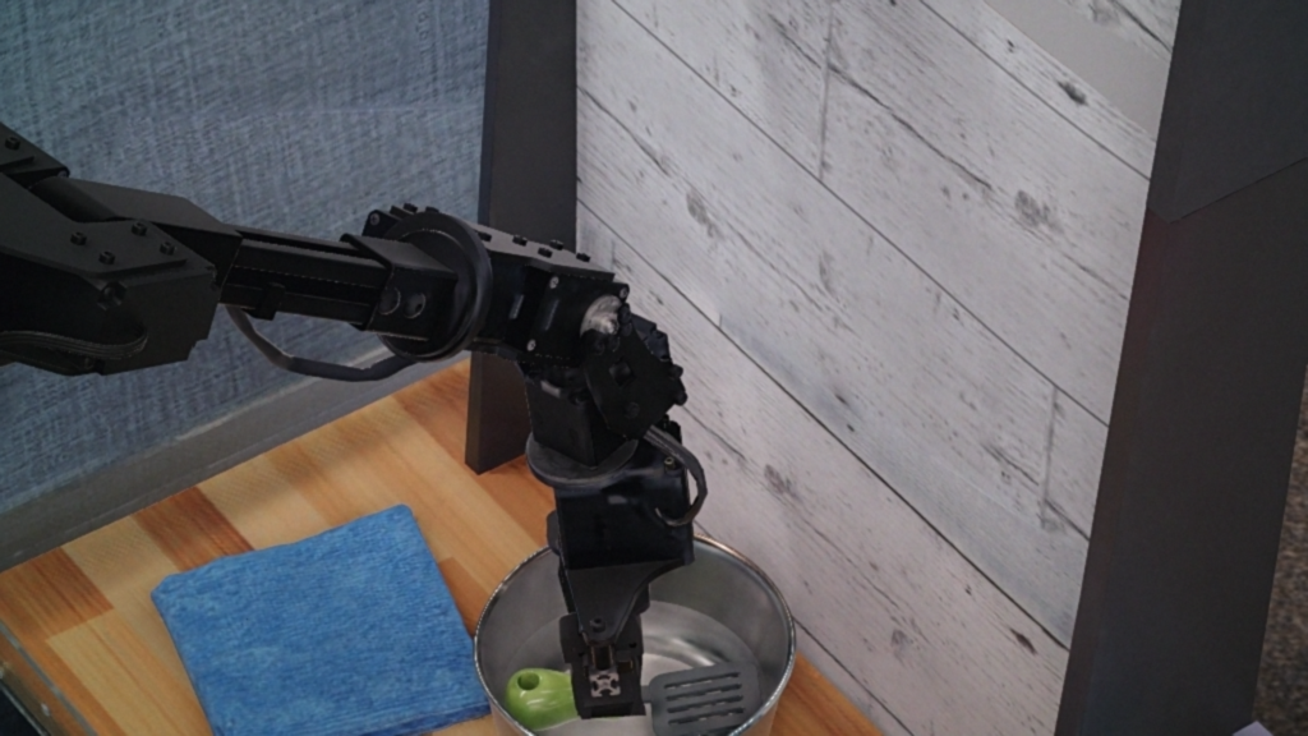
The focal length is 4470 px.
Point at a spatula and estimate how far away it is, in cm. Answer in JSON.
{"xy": [750, 677], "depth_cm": 162.9}
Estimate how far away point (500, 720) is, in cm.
159.2
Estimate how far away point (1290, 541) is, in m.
2.47
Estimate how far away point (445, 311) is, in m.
1.43
